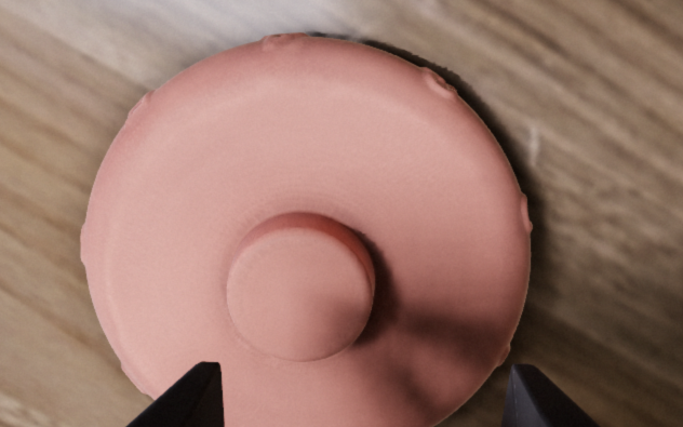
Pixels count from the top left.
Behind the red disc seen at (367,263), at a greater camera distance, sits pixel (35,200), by 22 mm.
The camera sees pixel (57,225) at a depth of 169 mm.
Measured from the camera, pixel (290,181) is 146 mm away.
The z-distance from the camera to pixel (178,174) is 147 mm.
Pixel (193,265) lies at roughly 152 mm from the camera.
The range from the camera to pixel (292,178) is 146 mm.
